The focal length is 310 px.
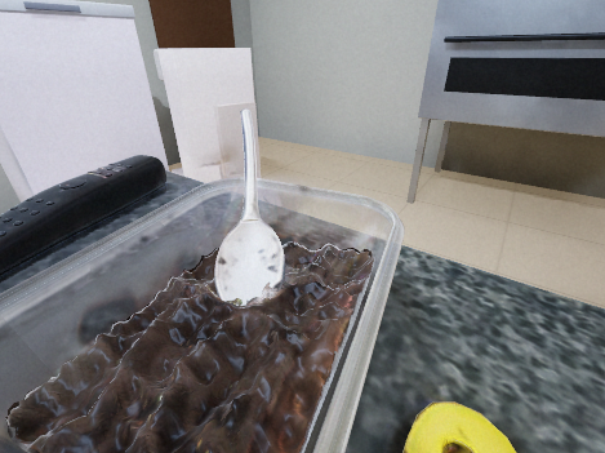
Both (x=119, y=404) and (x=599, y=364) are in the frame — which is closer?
(x=119, y=404)

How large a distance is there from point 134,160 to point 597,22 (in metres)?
1.933

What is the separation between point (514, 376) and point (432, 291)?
5.9cm

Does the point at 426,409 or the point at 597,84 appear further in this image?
the point at 597,84

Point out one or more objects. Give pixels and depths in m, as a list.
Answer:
- white plastic spoon (258,243): 0.164 m
- black remote control (56,209): 0.232 m

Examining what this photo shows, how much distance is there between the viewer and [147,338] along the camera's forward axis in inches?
4.73

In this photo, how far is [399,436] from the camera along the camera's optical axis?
120mm

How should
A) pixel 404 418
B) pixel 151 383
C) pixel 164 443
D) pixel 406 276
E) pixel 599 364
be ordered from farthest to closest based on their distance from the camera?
pixel 406 276
pixel 599 364
pixel 404 418
pixel 151 383
pixel 164 443

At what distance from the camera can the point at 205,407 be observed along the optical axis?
9.7 centimetres

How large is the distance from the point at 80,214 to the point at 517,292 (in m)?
0.321

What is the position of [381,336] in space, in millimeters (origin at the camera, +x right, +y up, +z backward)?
(41, -58, -162)

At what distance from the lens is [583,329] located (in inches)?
6.48

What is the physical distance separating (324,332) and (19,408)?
0.334 ft

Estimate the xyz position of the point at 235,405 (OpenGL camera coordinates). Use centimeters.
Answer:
(-1.8, -4.9, -8.4)

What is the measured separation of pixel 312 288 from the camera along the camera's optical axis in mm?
139

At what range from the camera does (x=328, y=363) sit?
0.100 m

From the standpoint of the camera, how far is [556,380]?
140 millimetres

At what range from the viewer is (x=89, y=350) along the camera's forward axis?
118mm
